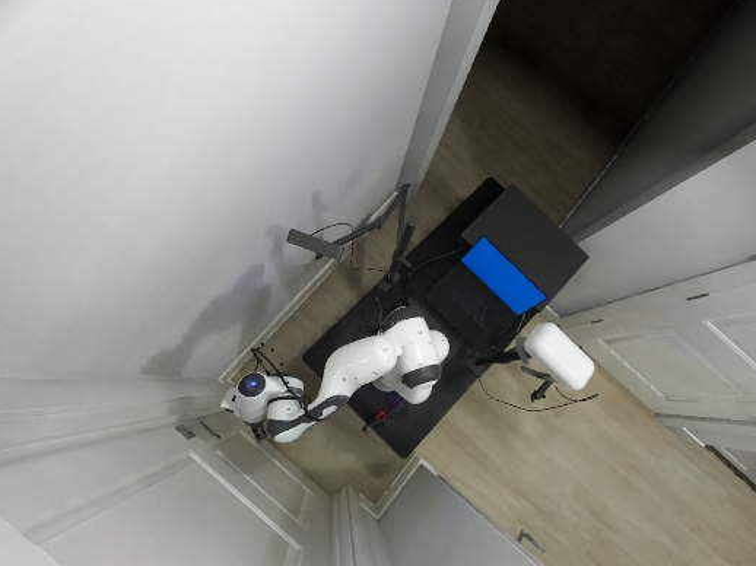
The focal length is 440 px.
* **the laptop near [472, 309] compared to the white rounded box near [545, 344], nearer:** white rounded box
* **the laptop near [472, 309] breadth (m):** 0.38
